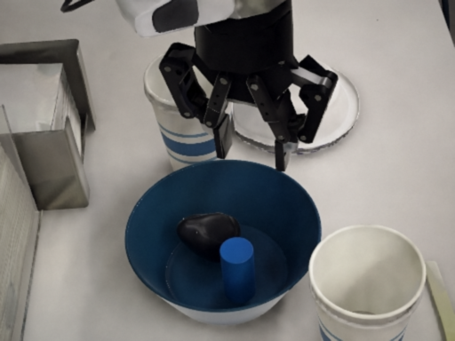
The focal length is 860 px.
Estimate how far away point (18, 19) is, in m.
1.121
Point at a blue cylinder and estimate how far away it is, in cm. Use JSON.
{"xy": [239, 260], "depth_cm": 75.1}
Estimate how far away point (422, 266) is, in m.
0.658
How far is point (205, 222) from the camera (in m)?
0.789
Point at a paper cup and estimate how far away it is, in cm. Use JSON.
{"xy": [361, 259], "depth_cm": 71.4}
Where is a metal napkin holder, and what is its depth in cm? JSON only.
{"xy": [58, 154], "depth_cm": 83.3}
